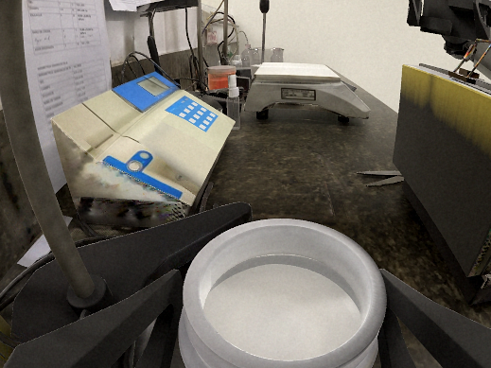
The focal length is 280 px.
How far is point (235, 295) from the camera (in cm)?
13.4
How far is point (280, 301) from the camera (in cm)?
13.3
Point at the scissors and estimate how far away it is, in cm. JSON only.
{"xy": [388, 173], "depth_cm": 40.0}
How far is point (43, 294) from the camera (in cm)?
15.1
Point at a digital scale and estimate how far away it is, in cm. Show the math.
Location: (327, 95)
Endpoints: (246, 97), (367, 105)
Apparent size = sqrt((367 - 246)^2 + (105 - 97)^2) = 121 px
True size ≈ 26.6 cm
Depth = focal length * true size / apparent size = 280 * 26.6 / 121 = 61.6 cm
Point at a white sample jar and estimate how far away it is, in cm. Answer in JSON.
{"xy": [271, 281], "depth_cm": 14.4}
